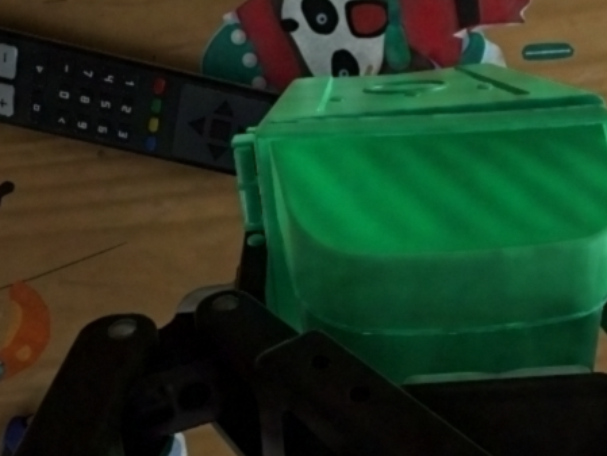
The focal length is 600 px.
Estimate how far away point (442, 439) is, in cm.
7.2
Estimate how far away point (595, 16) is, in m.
0.24
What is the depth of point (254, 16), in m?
0.24
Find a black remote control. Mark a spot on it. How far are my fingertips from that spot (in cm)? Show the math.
Where the fingertips would meet: at (414, 222), depth ≈ 16.7 cm
Black remote control: at (46, 77), depth ≈ 22.7 cm
Ahead = object depth − fingertip depth = 22.7 − 16.7 = 6.0 cm
Right of the fingertips ≈ -13.0 cm
Down from the fingertips ≈ -4.9 cm
Straight-line distance = √(ahead² + right² + down²) = √(6.0² + (-13.0)² + (-4.9)²) = 15.1 cm
